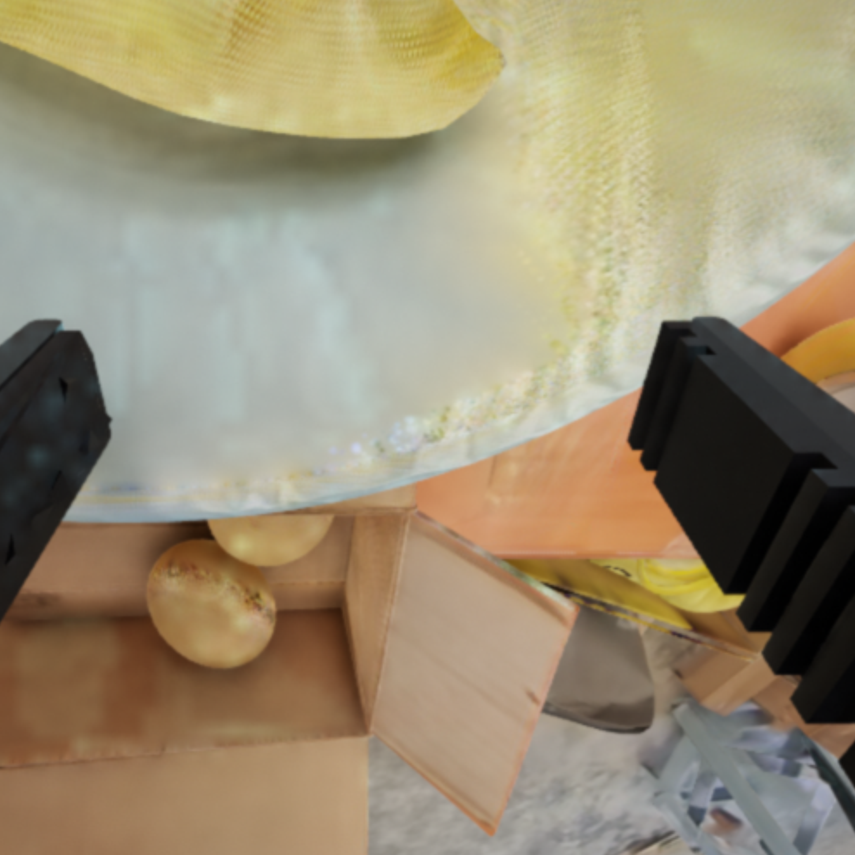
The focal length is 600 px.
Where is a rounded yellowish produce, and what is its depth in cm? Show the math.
Pixel: (210, 603)
Opposite edges: (152, 570), (268, 640)
Apparent size = √((268 - 152)² + (640 - 570)²) = 135 px
Physical size ≈ 5.5 cm
Depth = focal length · physical size / apparent size = 600 · 5.5 / 135 = 24.4 cm
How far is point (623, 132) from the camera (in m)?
0.145
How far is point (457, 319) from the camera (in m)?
0.138
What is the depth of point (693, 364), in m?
0.061
